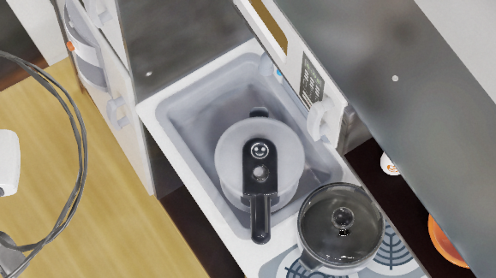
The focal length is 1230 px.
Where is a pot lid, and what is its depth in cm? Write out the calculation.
Location: (326, 220)
Edges: (314, 190), (364, 260)
Size in the image = √((364 - 314)² + (260 - 190)²) = 86 px
Real size ≈ 12.0 cm
Distance = focal length × real size / size in the image = 1230 × 12.0 / 86 = 171.6 cm
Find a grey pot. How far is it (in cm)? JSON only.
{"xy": [337, 271], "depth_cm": 171.3}
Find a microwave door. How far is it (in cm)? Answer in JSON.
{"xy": [286, 57], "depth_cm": 158.9}
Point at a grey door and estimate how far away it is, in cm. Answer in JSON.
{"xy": [98, 57], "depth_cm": 186.3}
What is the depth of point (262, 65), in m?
1.71
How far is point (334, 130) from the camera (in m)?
1.54
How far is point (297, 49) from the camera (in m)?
1.49
